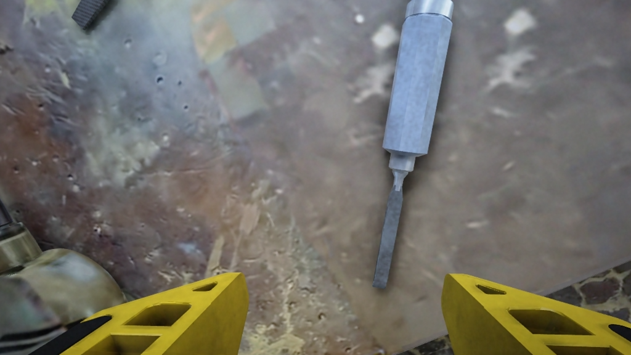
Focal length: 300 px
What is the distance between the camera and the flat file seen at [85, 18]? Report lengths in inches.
9.0 in

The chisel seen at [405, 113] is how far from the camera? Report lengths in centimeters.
19.2 cm

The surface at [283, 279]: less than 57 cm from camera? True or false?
true

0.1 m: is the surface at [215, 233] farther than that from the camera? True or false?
true

